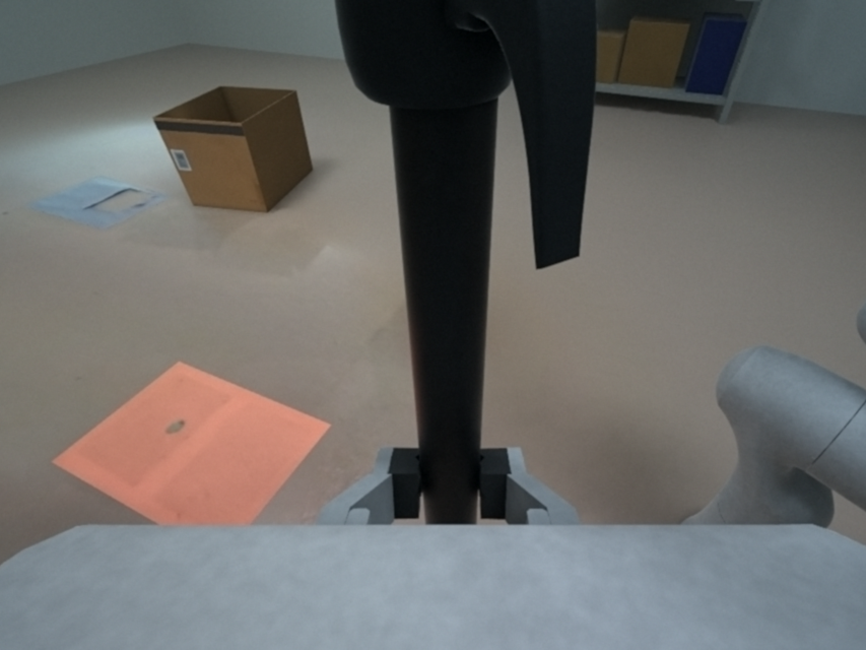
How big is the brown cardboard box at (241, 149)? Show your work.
Actual size ~ 48.0 cm
Edges: (180, 178), (303, 121)
Apparent size = sqrt((303 - 180)**2 + (178 - 121)**2) = 136 px
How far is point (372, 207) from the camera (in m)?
1.633
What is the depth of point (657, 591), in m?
0.094
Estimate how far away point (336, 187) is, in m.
1.758
